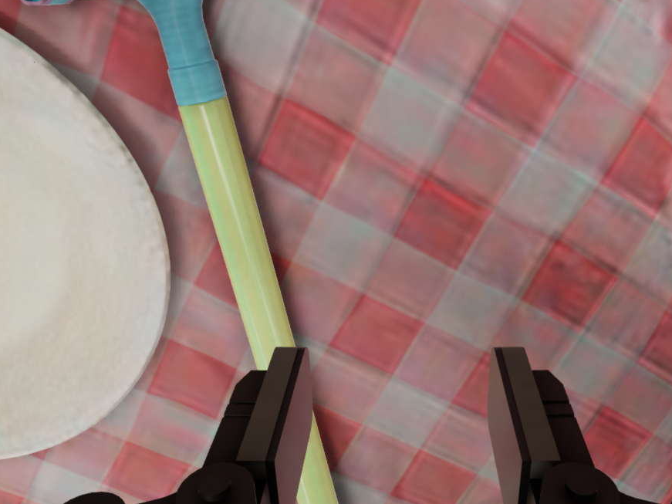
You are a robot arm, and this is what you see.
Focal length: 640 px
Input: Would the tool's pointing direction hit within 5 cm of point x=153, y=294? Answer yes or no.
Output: No.
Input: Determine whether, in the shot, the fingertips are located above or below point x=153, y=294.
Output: Below.
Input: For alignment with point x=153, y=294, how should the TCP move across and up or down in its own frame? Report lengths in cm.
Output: Left: 10 cm, down: 4 cm.
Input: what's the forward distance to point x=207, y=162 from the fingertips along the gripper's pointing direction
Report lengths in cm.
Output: 11 cm.
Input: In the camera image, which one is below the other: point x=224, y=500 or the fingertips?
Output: Point x=224, y=500.
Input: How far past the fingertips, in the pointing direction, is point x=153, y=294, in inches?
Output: 4 in.
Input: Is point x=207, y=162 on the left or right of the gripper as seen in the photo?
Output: Left.
